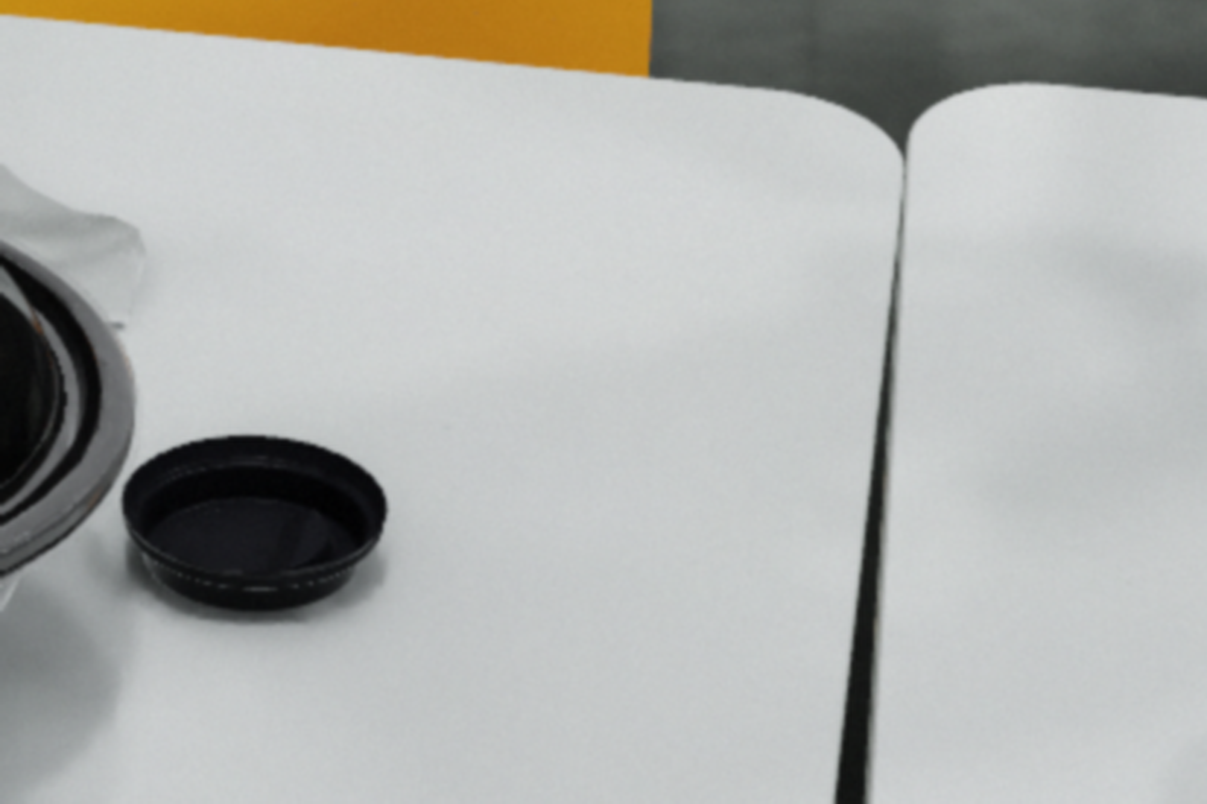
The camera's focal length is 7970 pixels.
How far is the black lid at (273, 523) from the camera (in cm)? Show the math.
True size ≈ 7.9 cm
Endpoints: (126, 523), (382, 523)
Size in the image = 382 - 126 = 256 px
Distance = focal length × true size / size in the image = 7970 × 7.9 / 256 = 245.9 cm
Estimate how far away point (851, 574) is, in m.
2.526
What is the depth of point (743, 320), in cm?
266.1
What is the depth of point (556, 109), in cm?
277.7
